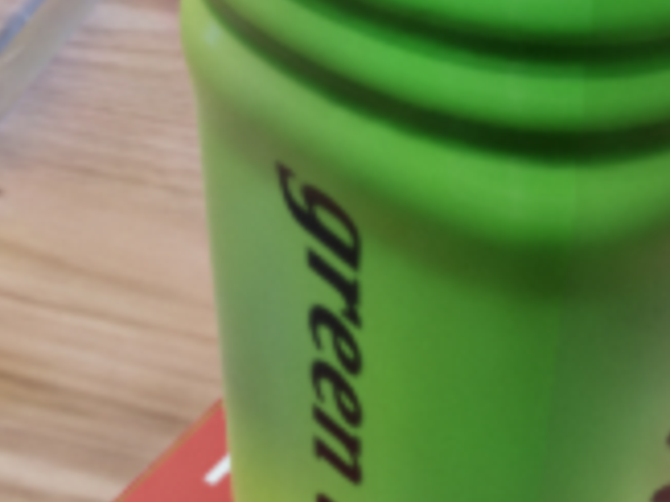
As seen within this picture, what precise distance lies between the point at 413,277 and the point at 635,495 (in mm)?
40

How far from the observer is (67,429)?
1.121 ft

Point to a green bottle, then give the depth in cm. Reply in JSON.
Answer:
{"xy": [581, 125], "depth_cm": 12.8}

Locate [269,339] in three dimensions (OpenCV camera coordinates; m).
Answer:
(-0.007, 0.010, 0.170)

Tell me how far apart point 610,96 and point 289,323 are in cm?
5.1

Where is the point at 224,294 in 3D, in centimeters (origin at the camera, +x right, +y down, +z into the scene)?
(-1.2, 0.5, 17.5)

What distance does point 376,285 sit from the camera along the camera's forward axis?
0.15 m

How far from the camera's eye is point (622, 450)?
0.16 m

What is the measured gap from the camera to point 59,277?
14.90 inches

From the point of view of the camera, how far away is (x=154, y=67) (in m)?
0.44

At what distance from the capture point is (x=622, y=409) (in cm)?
15.3

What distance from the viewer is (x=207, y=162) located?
0.17 metres

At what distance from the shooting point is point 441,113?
0.13 meters
